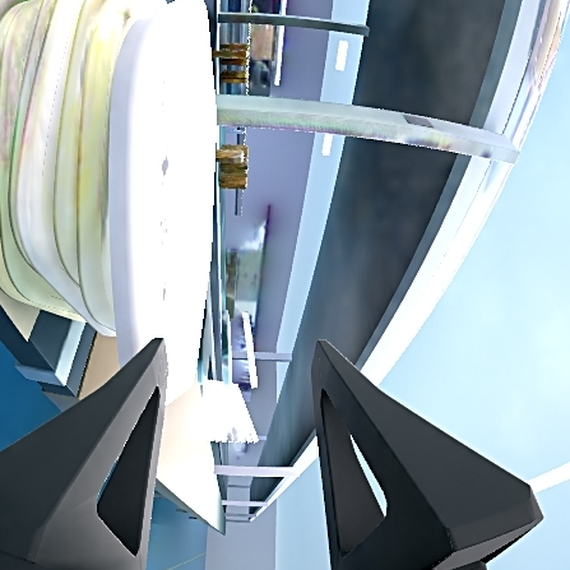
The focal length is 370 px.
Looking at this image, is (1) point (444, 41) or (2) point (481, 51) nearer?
(2) point (481, 51)

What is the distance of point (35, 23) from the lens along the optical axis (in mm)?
109

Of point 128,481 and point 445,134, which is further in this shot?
point 445,134

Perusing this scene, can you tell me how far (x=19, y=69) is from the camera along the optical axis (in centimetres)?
11.0

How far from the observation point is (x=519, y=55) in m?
0.372

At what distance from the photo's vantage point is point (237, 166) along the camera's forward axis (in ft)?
4.654

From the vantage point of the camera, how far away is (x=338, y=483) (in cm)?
8.9

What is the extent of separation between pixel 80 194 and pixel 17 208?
29mm

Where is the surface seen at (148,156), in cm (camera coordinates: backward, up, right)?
(-10.7, 4.1, -4.3)

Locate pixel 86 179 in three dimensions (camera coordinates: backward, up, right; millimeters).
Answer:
(-134, 44, -83)

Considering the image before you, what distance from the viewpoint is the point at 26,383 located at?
1271 mm

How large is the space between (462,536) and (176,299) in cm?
16.1

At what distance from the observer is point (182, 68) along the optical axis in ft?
0.462

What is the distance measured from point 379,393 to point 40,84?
0.538 feet

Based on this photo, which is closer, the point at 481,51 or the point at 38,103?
the point at 38,103

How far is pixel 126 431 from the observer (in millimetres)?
68

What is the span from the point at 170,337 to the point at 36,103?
0.120 m
